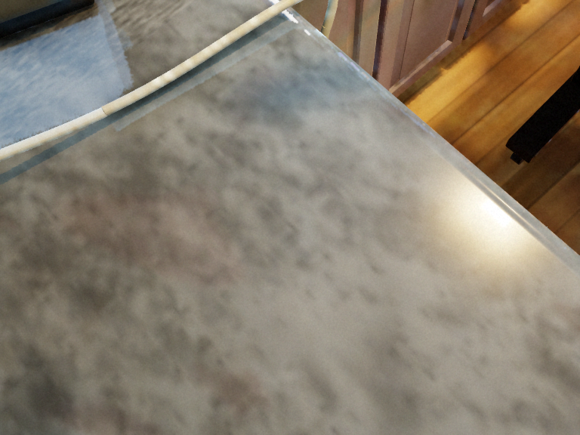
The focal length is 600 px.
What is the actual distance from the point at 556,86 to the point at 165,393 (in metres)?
1.454

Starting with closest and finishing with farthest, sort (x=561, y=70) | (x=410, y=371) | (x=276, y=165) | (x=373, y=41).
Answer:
(x=410, y=371), (x=276, y=165), (x=373, y=41), (x=561, y=70)

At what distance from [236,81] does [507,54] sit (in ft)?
4.170

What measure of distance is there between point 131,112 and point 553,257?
1.312 ft

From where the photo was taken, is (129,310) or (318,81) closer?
(129,310)

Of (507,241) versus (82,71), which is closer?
(507,241)

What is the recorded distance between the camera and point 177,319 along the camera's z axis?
0.500m

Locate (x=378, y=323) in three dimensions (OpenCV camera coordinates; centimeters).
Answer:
(7.2, 8.6, 48.9)

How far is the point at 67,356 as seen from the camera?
49.4cm

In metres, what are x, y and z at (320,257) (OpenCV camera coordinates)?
(0.026, 0.034, 0.512)

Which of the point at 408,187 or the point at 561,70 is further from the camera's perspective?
the point at 561,70

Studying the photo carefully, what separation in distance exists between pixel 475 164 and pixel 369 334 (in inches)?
44.73

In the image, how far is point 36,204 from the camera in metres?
0.546

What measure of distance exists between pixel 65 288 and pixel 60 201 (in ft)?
0.273

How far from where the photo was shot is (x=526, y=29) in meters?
1.660

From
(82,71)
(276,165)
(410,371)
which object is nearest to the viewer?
(410,371)

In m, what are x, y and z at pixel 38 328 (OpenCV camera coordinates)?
(-0.211, 0.093, 0.504)

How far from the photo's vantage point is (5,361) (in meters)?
0.496

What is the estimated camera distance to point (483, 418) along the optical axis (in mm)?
458

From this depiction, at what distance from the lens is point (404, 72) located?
1362mm

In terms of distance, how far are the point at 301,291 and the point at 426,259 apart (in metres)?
0.108

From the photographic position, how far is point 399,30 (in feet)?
3.943

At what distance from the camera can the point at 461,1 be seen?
1309mm
